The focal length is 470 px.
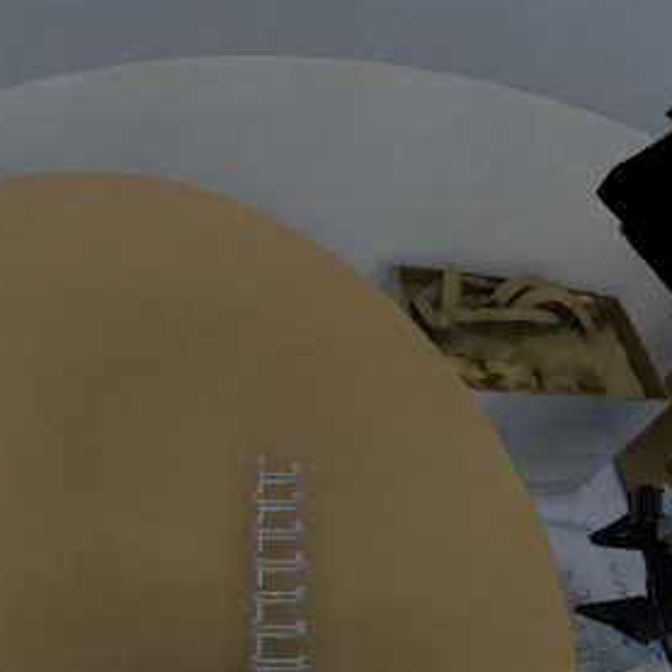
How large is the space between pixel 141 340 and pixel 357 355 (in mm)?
75

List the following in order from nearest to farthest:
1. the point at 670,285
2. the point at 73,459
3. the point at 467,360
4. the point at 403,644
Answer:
the point at 670,285 < the point at 403,644 < the point at 73,459 < the point at 467,360

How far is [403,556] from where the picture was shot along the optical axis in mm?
116

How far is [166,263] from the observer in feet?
0.609

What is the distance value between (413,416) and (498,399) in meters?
0.300

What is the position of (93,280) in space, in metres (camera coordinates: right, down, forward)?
(-0.097, -0.026, 0.175)

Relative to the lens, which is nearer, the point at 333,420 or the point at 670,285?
the point at 670,285

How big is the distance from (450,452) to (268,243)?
11.5 cm

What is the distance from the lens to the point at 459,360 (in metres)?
0.453

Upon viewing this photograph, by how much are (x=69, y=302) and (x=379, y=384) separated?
0.122 meters

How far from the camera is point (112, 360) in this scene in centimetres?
14.8

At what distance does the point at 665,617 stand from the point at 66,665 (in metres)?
0.423

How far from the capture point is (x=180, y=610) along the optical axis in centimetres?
9.8

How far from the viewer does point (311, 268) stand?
19.2 cm

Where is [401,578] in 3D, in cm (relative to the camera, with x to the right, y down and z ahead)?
(1.9, 6.2, 11.2)

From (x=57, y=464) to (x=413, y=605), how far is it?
11.0cm

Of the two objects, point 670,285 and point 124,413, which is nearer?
point 670,285

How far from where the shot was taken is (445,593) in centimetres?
11.0

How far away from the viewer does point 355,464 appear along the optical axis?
0.438 ft

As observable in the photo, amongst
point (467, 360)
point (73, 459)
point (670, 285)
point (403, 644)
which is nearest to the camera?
point (670, 285)

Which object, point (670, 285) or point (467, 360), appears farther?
point (467, 360)

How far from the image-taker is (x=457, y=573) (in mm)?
114

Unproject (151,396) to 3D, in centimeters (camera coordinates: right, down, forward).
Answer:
(-5.8, 1.8, 14.0)
